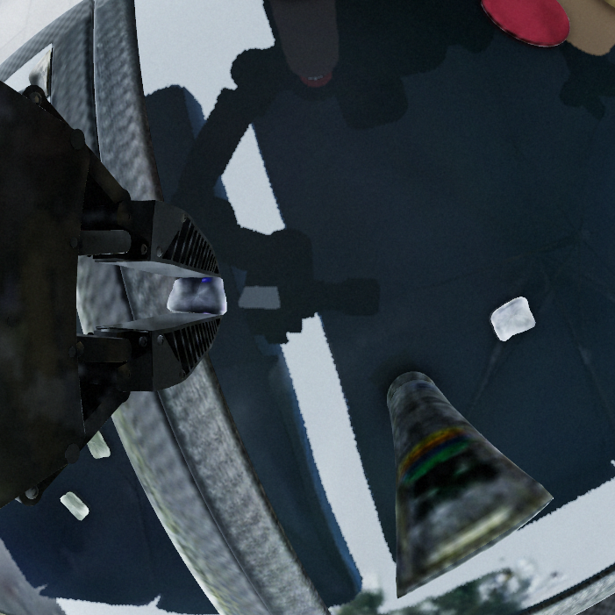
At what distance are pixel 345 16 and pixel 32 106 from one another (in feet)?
0.903

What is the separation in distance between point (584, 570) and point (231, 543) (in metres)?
0.324

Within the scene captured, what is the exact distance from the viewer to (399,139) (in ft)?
0.760

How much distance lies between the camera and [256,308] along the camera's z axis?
24.8cm

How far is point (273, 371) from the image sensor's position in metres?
0.247

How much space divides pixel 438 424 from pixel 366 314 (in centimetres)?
10.8

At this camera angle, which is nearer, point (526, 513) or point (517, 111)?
point (526, 513)

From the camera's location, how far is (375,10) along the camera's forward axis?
0.230 metres

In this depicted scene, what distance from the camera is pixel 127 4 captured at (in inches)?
10.19

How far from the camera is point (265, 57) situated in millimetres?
242

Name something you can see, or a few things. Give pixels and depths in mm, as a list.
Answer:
- red round coaster (510,6): 209 mm
- tall striped container (477,505): 92 mm

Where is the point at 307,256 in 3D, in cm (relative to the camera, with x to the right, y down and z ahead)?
(0.0, -3.3, 24.2)

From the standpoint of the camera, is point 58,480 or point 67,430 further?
point 58,480

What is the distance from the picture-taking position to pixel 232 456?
0.248m

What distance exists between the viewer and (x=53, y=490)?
0.283 metres

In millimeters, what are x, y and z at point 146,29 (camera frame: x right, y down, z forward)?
(-156, -253, 257)

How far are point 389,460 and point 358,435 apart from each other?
29mm
